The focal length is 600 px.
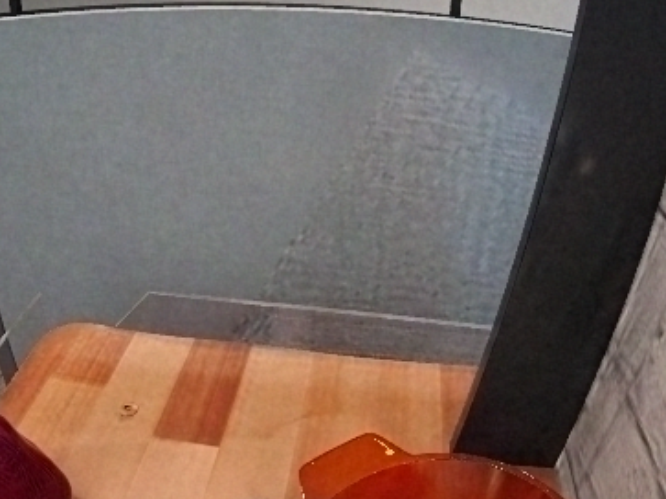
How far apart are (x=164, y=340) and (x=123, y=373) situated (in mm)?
29

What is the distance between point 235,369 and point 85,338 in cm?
8.0

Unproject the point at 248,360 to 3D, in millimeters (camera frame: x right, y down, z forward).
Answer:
(-39, 51, 272)

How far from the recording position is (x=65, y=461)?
0.212 meters

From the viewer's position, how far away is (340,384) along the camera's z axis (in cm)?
26.2

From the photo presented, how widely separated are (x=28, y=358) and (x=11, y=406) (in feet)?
0.106

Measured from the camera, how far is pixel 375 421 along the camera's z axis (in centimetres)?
24.4

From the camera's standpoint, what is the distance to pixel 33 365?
0.256 metres

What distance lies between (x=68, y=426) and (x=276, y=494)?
94 mm

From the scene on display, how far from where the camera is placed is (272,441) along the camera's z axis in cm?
23.2

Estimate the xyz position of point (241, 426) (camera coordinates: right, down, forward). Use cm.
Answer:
(-3.7, 7.3, 23.7)

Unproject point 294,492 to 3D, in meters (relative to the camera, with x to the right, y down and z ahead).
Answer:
(-0.014, 0.091, 0.211)

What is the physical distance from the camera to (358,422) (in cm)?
24.3

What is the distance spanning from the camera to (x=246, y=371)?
26.6 centimetres

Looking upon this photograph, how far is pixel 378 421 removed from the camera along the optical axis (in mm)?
244

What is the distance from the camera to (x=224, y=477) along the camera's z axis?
21.4cm
